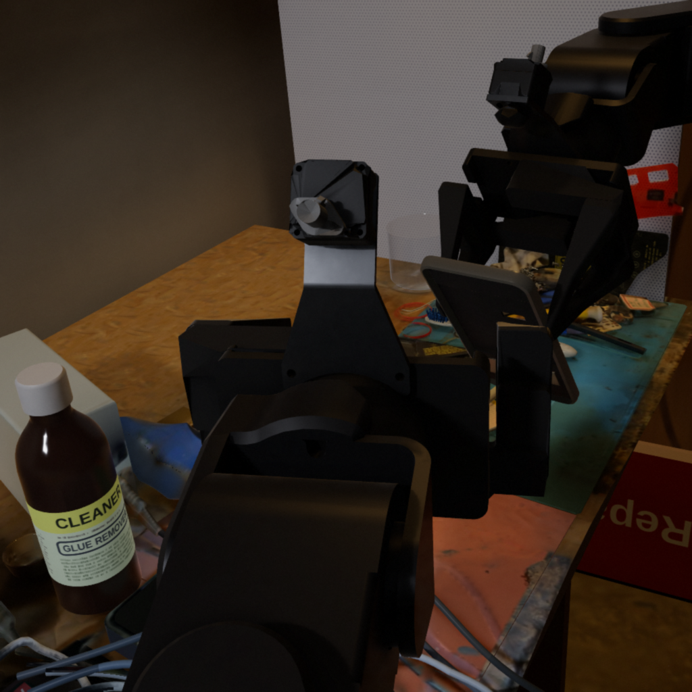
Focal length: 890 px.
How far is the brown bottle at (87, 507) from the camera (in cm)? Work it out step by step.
Actual span ≈ 5.4 cm
Endpoints: (33, 523), (122, 498)
Span in the image = √((122 − 33)² + (523 − 498)²) = 92 px
Depth = focal length × actual span ÷ span in the image = 890 × 5.4 ÷ 92 = 52.2 cm
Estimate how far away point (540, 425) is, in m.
0.341
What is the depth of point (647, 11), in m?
0.611
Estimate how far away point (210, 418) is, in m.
0.370
